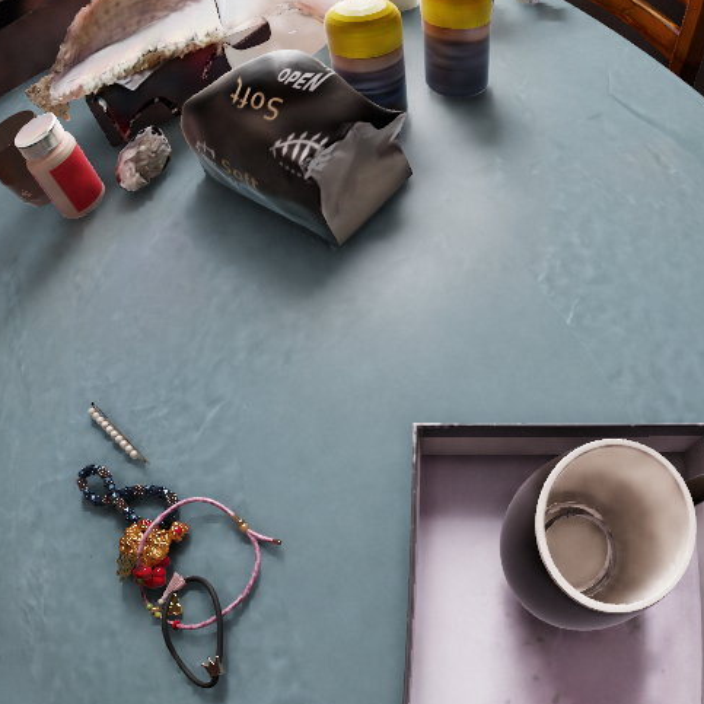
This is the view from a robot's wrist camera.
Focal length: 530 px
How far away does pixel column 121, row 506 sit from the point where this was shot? 283 millimetres, roughly.
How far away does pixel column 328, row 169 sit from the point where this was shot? 333 millimetres, roughly.
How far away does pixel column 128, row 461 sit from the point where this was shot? 307 millimetres, roughly.
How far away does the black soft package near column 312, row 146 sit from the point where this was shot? 323 millimetres, roughly.
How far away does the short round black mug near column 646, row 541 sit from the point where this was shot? 228 millimetres, roughly.
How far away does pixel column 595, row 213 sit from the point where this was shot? 359 millimetres, roughly.
